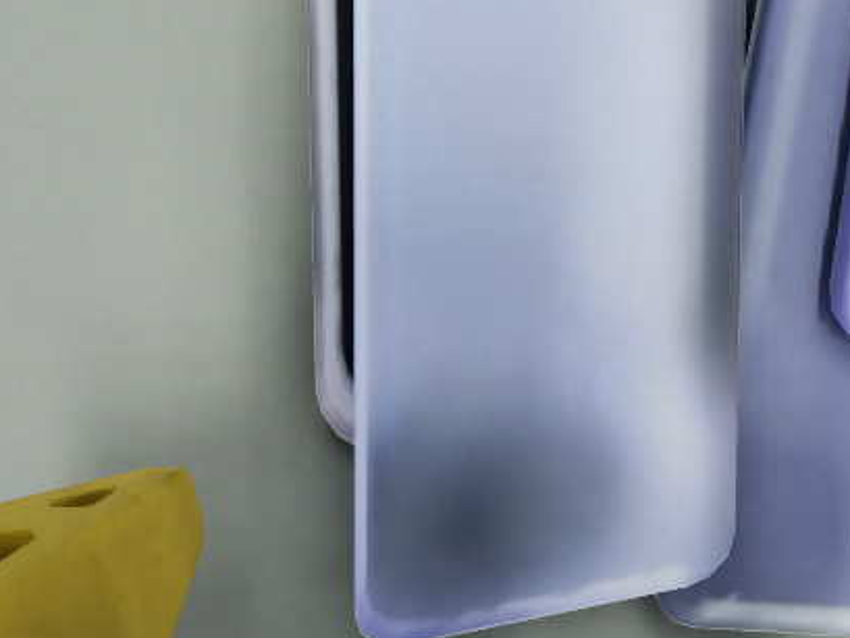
Estimate how far the spot at pixel (x=373, y=503) sits to the left or right of the gripper tips. No need to be exact. Say it as you would aloud. -> three centimetres to the left
To get my fingers lined up with the spot at pixel (x=300, y=298), which way and how far do I move sideways? No need to be exact. Say it as you would aloud. -> five centimetres to the left
vertical gripper-frame offset to the pale phone at (x=553, y=1)? No need to be exact. Say it as you would aloud. -> six centimetres up
